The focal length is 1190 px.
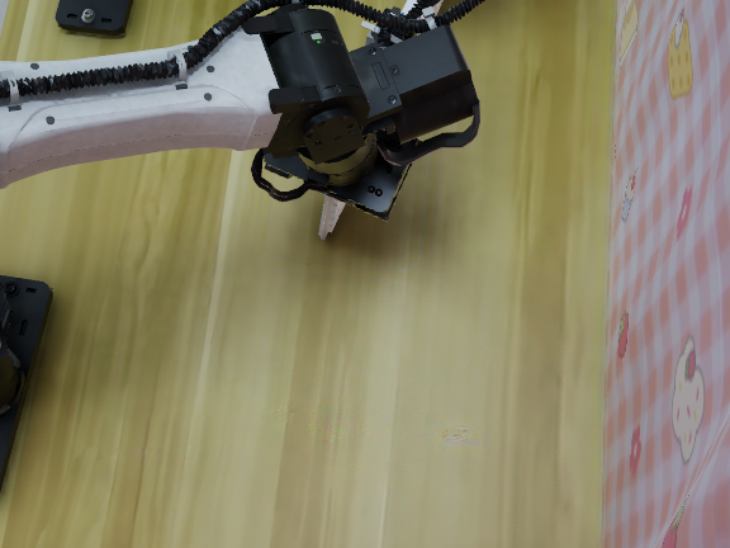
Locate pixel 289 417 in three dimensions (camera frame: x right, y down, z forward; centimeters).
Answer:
(-6.5, 12.4, 103.1)

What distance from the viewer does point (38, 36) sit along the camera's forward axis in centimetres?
117.2

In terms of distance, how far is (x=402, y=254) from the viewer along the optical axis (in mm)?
1077

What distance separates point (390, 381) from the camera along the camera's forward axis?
1038 mm

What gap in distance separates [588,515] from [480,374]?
0.482 feet

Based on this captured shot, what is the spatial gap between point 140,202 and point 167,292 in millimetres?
95

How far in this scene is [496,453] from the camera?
1.012m

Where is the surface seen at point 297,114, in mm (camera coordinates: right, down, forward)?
(-41, -95, 715)

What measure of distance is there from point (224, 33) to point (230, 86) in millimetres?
34

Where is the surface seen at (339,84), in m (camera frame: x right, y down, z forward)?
(-0.016, -0.114, 0.717)

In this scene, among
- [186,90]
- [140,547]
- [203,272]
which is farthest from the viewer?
[203,272]

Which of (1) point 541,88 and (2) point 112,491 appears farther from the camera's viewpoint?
(1) point 541,88

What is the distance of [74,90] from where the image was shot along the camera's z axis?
26.02 inches

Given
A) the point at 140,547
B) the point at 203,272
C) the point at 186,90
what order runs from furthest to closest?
the point at 203,272 → the point at 140,547 → the point at 186,90

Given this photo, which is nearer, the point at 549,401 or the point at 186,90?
the point at 186,90

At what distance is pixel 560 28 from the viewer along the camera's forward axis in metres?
1.147

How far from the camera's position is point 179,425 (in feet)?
3.389

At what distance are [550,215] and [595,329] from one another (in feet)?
0.369

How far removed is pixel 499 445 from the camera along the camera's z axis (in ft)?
3.328

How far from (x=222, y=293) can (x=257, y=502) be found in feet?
0.627

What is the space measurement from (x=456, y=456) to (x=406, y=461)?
43mm

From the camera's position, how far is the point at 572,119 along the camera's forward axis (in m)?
1.114
